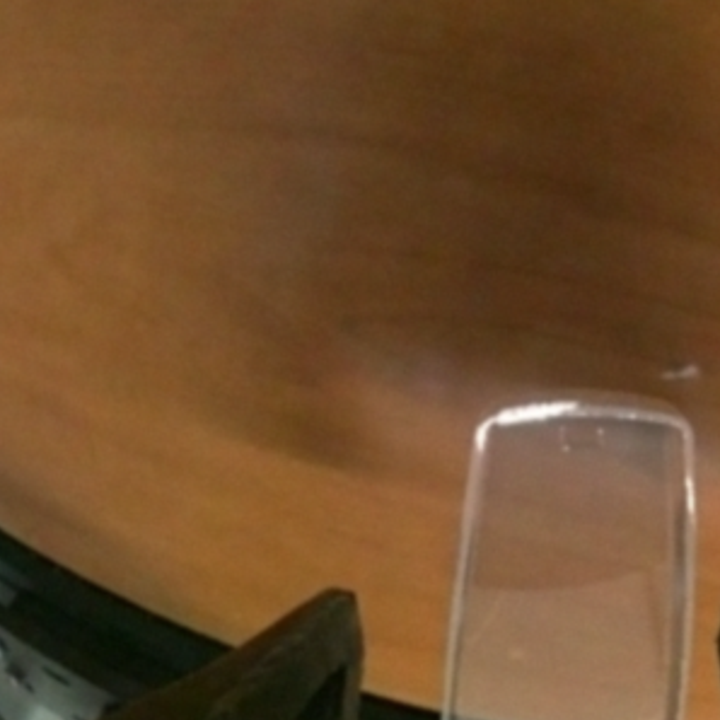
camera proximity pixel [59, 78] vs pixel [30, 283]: Pixel [59, 78]
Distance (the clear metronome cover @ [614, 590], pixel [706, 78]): 115 mm
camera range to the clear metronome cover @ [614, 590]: 109 mm
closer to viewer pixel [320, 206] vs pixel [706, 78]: Pixel [706, 78]
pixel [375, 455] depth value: 118 mm
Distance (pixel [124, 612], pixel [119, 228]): 152 mm
